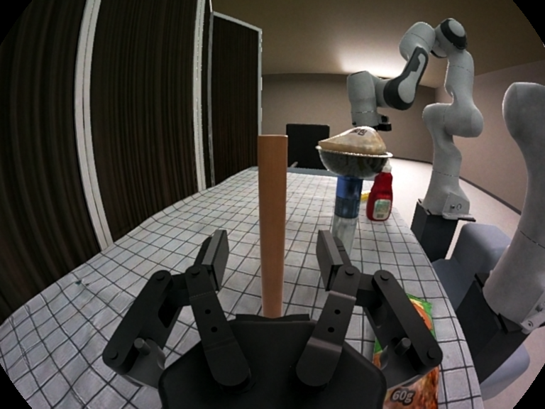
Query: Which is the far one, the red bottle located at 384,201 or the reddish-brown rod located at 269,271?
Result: The red bottle
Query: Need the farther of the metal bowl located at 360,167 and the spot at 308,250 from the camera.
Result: The spot at 308,250
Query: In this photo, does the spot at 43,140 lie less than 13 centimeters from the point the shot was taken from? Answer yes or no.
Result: No
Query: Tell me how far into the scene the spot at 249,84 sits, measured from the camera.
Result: 140.3 centimeters
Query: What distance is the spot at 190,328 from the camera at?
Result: 24.9 centimeters
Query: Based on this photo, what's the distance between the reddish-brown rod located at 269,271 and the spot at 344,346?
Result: 15.6 centimeters
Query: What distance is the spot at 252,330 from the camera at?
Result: 7.5 centimeters
